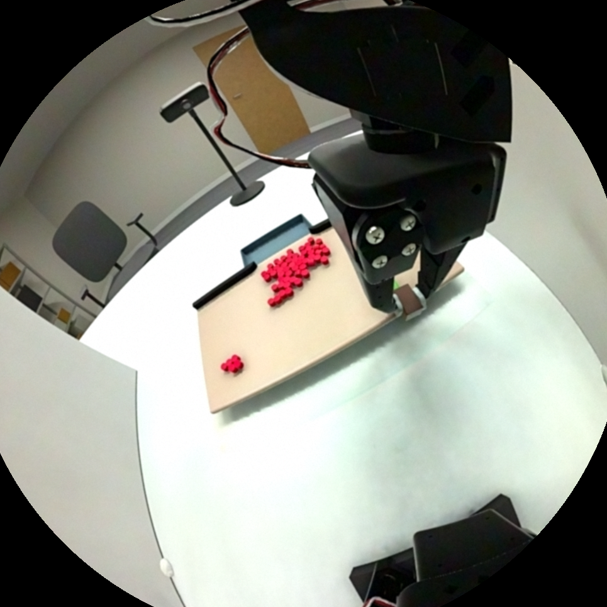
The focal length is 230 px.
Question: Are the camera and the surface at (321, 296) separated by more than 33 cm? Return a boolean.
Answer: False

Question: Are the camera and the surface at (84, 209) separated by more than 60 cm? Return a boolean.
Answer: True

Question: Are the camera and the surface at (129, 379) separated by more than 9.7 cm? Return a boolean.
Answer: True

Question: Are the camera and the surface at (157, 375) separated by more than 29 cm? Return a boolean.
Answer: False

